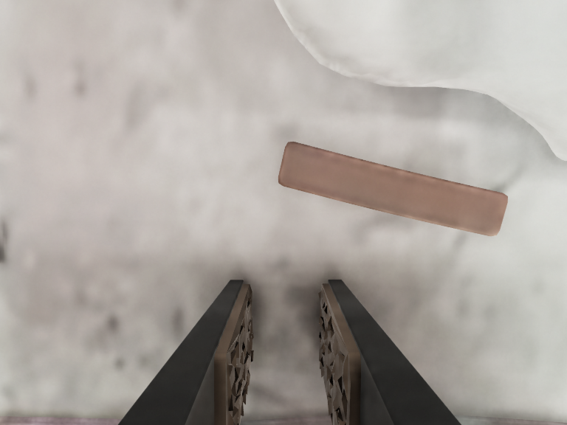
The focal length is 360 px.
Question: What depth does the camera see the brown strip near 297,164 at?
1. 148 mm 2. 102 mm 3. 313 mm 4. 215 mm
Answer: 2

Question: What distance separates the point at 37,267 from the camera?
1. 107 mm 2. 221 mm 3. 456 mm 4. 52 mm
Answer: 1

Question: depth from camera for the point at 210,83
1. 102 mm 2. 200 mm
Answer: 1

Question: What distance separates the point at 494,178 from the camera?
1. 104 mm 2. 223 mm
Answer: 1

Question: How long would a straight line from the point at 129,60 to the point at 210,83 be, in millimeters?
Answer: 23 mm

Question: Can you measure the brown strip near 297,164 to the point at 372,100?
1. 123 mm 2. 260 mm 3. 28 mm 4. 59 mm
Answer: 3

